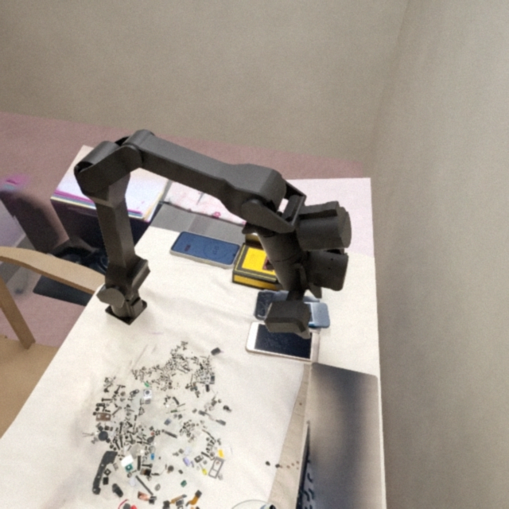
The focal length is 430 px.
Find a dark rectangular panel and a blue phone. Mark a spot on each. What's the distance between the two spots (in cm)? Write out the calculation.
Dark rectangular panel: pixel (331, 442), depth ~ 74.0 cm
Blue phone: pixel (189, 246), depth ~ 104.5 cm
Difference across the image ~ 45.1 cm
Depth difference = 104.5 - 74.0 = 30.5 cm
Distance = sqrt(difference across the image**2 + depth difference**2) = sqrt(45.1**2 + 30.5**2) = 54.4 cm
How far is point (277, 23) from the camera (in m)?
2.211
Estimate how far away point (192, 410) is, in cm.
77.8
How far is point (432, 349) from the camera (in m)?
1.054
